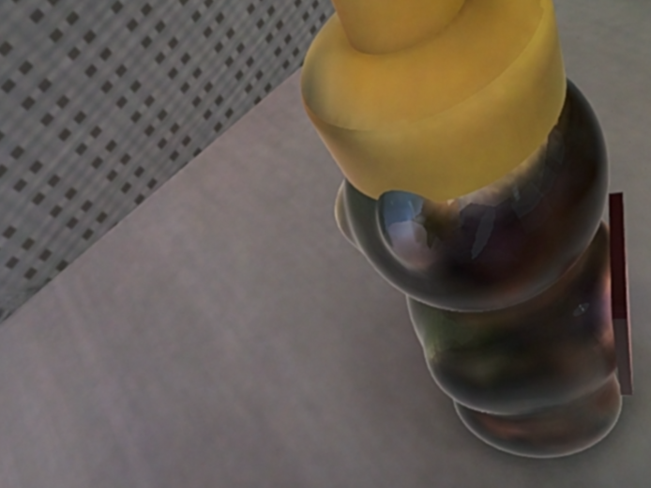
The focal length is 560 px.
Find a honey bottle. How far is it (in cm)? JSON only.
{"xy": [540, 387], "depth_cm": 13.4}
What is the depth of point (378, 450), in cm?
20.5
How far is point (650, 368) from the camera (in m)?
0.185
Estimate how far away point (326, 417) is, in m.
0.220
